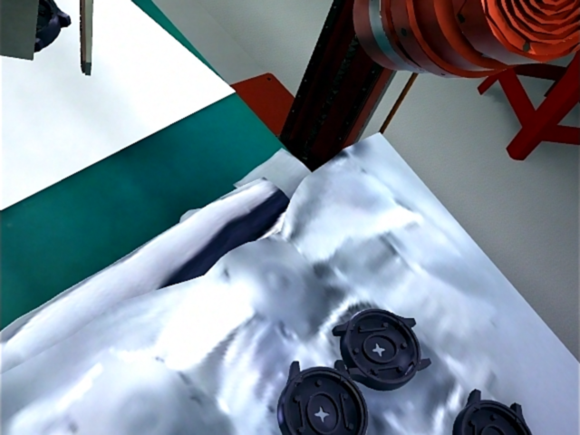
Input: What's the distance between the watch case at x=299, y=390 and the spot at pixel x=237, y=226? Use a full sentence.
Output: The estimated distance from the spot at pixel x=237, y=226 to the watch case at x=299, y=390 is 11.7 centimeters.
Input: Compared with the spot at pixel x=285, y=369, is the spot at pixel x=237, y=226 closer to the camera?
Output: No.
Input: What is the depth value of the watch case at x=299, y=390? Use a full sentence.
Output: The camera sees the watch case at x=299, y=390 at a depth of 30.9 centimeters.
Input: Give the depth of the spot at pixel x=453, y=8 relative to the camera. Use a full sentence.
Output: The z-distance from the camera to the spot at pixel x=453, y=8 is 22.6 centimeters.
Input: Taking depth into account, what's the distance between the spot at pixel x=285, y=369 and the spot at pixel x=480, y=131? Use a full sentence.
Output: Measured in 3D, the distance from the spot at pixel x=285, y=369 to the spot at pixel x=480, y=131 is 180.5 centimeters.
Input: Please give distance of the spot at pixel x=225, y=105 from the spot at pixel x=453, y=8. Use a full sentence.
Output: The real-world distance between the spot at pixel x=225, y=105 and the spot at pixel x=453, y=8 is approximately 38.3 centimeters.
